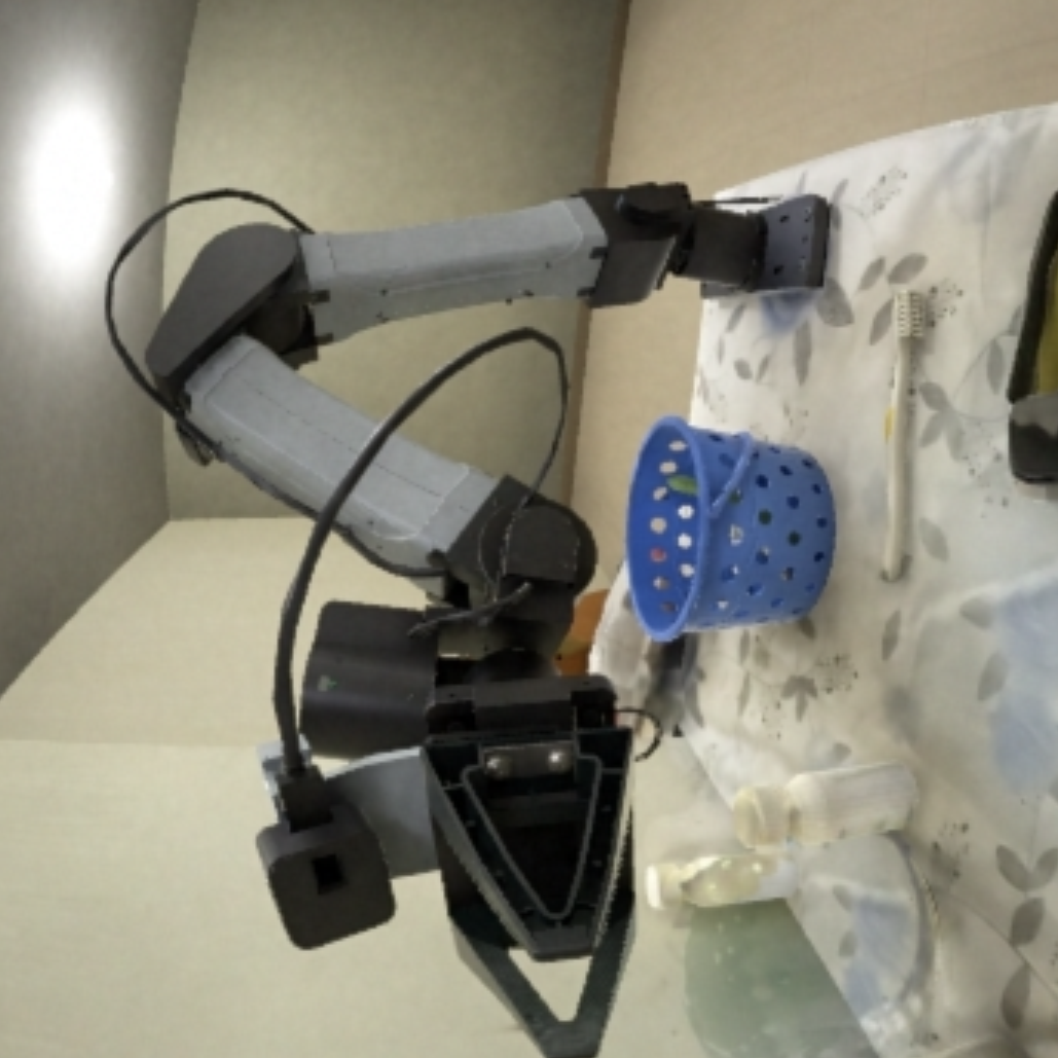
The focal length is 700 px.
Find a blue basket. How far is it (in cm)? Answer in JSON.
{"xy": [741, 461], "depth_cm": 40.3}
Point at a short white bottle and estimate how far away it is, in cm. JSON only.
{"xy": [865, 803], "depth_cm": 33.9}
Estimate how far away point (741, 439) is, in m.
0.439
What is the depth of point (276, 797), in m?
0.219
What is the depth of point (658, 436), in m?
0.481
